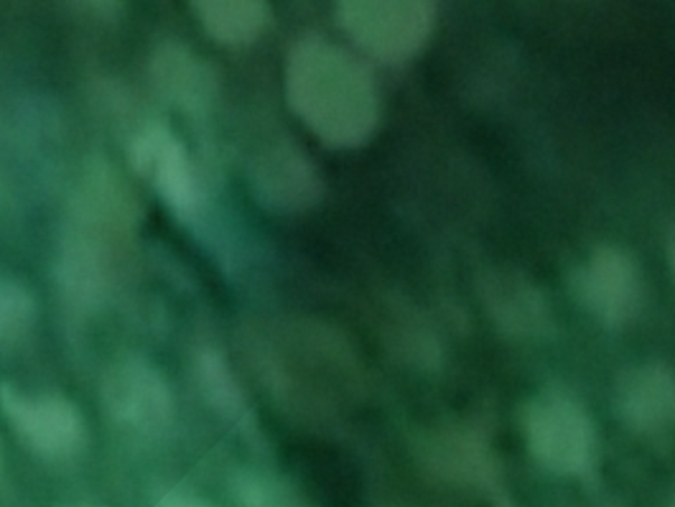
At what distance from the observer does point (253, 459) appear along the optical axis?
15.9 centimetres

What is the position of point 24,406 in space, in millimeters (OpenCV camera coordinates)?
(-24, 12, 165)

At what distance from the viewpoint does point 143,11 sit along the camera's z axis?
16.5cm

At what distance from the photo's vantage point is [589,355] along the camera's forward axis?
15.8cm

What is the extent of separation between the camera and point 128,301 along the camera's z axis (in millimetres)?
164

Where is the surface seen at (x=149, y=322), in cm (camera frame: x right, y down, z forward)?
(-1.4, 0.5, 16.3)

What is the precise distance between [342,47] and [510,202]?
0.017 m

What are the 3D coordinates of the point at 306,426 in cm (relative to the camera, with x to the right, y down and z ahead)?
(-0.2, 1.3, 15.9)

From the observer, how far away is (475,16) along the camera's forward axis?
0.158 metres

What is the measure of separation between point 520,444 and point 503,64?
0.091ft

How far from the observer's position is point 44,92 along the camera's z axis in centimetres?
16.8

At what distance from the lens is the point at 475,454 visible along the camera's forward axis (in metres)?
0.158

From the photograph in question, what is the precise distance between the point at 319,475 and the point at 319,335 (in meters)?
0.010

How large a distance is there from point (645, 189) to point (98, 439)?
0.045m

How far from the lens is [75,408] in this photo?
0.536 ft

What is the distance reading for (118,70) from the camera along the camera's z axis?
0.544 ft
